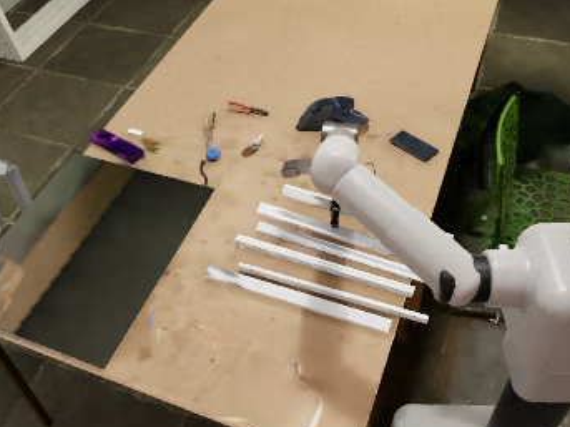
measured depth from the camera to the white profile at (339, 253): 1702 mm
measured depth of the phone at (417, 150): 1973 mm
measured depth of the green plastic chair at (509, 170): 2258 mm
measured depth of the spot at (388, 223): 1124 mm
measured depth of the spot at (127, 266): 1696 mm
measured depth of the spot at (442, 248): 1099 mm
